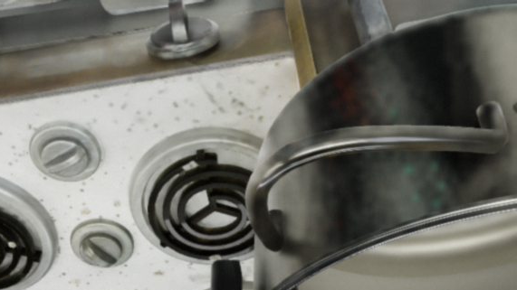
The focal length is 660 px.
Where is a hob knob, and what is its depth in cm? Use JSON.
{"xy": [93, 253], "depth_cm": 54.1}
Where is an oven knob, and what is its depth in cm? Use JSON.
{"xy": [169, 37], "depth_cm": 48.7}
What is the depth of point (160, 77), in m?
0.46
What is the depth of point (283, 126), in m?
0.17
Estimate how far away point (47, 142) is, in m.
0.49
